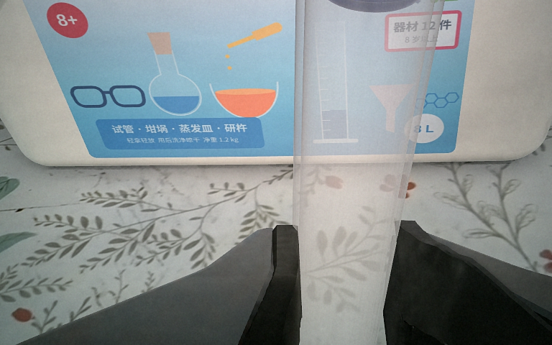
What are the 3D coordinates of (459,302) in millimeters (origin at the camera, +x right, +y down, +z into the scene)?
(18, 13, 65)

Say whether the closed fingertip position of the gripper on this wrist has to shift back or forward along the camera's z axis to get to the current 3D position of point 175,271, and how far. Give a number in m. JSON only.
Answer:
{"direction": "forward", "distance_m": 0.193}

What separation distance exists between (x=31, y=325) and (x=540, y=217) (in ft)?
0.753

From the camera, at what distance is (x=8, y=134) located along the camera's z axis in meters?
0.384

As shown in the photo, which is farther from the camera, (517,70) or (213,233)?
(213,233)

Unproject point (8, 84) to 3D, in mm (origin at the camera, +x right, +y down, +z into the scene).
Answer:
(-125, -41, 308)

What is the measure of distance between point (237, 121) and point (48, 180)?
0.115 meters

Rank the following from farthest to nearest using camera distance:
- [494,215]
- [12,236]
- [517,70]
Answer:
1. [12,236]
2. [494,215]
3. [517,70]

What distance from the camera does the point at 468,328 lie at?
0.063m

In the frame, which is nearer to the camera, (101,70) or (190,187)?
(101,70)

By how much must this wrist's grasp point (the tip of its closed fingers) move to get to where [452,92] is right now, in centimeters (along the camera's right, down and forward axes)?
(6.8, -4.9, 18.5)

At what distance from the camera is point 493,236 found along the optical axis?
29.2cm

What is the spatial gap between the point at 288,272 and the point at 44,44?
10.01 inches

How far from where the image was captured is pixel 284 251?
74mm

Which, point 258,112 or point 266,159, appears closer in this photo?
point 258,112

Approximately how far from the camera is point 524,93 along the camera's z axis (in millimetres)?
286

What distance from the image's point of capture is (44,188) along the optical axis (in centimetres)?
34.6

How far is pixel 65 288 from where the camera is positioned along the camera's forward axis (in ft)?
0.968

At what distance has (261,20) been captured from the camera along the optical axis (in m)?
0.267

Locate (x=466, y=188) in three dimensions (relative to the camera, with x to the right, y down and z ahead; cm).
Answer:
(9.1, 0.8, 31.5)

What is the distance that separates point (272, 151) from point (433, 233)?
86 millimetres

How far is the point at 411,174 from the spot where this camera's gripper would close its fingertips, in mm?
231

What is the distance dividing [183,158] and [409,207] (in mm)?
115

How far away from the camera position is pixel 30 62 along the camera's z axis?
0.972 feet

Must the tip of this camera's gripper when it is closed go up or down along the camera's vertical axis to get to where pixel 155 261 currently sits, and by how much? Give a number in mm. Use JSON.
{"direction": "down", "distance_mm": 26}

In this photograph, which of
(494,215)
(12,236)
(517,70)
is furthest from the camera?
(12,236)

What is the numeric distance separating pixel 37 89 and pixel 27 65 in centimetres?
1.4
